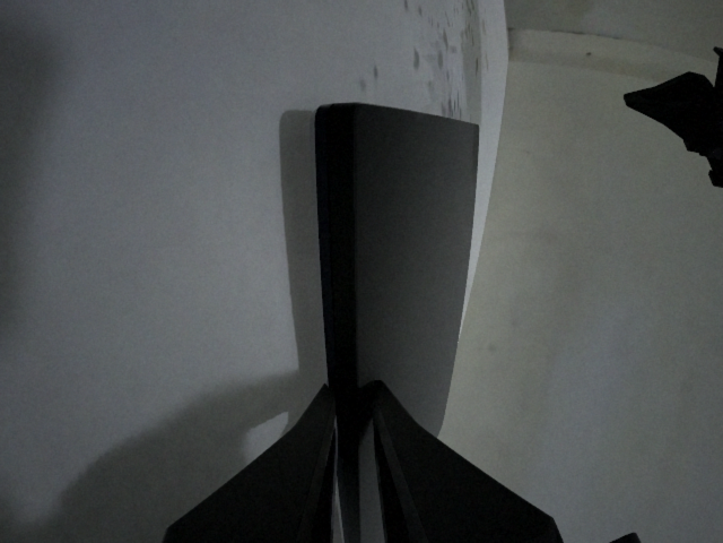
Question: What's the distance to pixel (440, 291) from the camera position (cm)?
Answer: It's 18.1 cm away.

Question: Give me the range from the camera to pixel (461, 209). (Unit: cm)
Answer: Roughly 20.5 cm from the viewpoint.

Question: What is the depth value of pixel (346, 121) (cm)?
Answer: Its depth is about 6.8 cm.

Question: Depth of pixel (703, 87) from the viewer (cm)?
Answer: 14.7 cm or so.

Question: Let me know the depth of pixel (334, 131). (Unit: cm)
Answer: Roughly 6.9 cm from the viewpoint.

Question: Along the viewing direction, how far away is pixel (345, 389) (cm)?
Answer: Roughly 9.7 cm from the viewpoint.

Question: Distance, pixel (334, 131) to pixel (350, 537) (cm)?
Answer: They're about 17.7 cm apart.

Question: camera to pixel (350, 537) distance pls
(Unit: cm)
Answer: About 14.0 cm from the camera.

